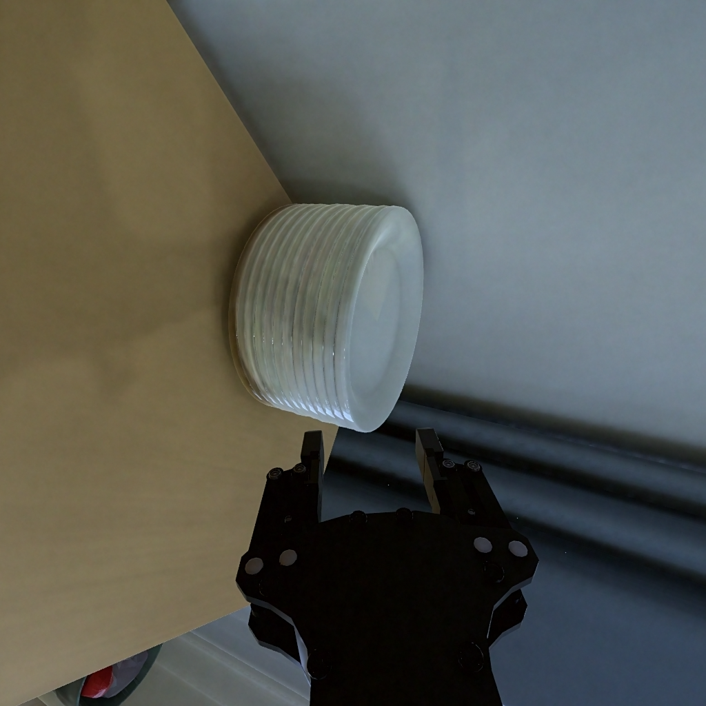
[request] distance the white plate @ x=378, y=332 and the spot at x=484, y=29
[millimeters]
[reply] Around 220 mm
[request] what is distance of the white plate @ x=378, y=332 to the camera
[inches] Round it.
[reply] Around 14 in
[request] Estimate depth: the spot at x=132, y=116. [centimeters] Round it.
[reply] Around 21 cm
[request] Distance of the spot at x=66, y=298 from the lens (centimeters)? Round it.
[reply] Around 19 cm
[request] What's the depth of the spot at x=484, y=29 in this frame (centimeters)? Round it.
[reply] Around 20 cm
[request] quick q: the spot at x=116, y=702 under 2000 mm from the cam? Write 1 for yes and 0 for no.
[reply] 1
